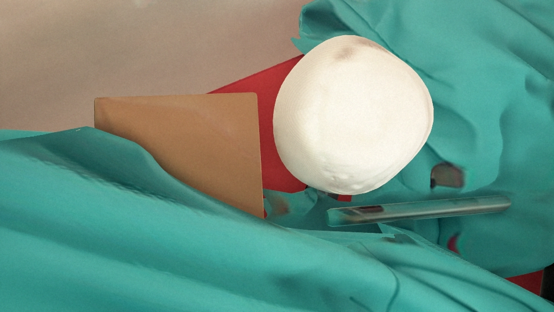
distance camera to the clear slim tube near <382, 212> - 14.7 inches.
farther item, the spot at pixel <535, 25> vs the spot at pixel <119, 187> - The spot at pixel <535, 25>.
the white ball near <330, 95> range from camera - 12.0 inches.
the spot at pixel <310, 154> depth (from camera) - 12.4 inches.
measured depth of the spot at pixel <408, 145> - 12.3 inches.
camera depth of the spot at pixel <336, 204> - 14.8 inches.
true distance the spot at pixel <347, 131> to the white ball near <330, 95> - 0.7 inches.
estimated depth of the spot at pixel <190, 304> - 11.4 inches.
